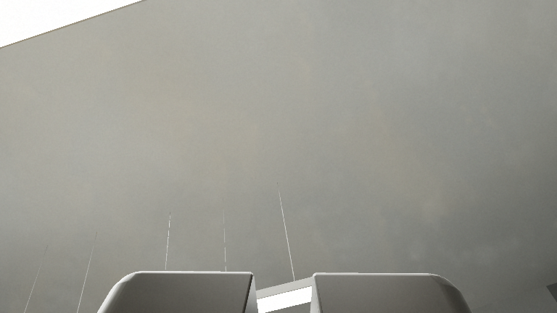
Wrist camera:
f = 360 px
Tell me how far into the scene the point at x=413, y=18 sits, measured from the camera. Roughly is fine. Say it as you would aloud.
Six feet

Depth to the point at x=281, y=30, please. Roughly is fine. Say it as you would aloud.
Six feet

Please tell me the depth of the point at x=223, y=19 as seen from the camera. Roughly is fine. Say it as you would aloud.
Six feet

